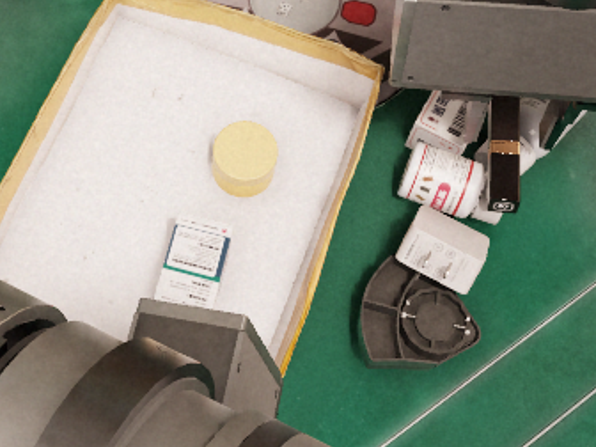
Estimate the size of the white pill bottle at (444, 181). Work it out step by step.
Physical size ≈ 4.6 cm
Edges: (406, 168), (480, 194)
Size in pixels = sqrt((480 - 406)^2 + (194 - 168)^2) = 78 px
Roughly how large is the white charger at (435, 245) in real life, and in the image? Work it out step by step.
Physical size ≈ 4.5 cm
Edges: (407, 231), (480, 267)
Size in pixels = sqrt((480 - 407)^2 + (267 - 231)^2) = 81 px
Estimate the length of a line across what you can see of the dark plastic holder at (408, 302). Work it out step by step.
Physical size ≈ 6.1 cm
Edges: (362, 298), (453, 356)
Size in pixels = sqrt((453 - 362)^2 + (356 - 298)^2) = 108 px
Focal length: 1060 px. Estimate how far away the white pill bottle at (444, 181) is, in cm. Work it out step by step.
Depth = focal length * physical size / size in pixels = 1060 * 4.6 / 78 = 62.5 cm
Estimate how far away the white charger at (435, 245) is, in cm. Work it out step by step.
Depth = focal length * physical size / size in pixels = 1060 * 4.5 / 81 = 58.9 cm
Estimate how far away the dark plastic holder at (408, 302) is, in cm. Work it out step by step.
Depth = focal length * physical size / size in pixels = 1060 * 6.1 / 108 = 59.9 cm
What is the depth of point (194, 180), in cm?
68.3
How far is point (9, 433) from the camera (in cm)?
21.2
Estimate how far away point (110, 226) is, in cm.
67.1
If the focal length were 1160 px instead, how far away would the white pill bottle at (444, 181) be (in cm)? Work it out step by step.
Depth = focal length * physical size / size in pixels = 1160 * 4.6 / 78 = 68.4 cm
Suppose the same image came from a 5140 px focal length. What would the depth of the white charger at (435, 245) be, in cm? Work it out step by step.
Depth = focal length * physical size / size in pixels = 5140 * 4.5 / 81 = 285.6 cm
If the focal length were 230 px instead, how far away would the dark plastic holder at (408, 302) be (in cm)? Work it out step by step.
Depth = focal length * physical size / size in pixels = 230 * 6.1 / 108 = 13.0 cm
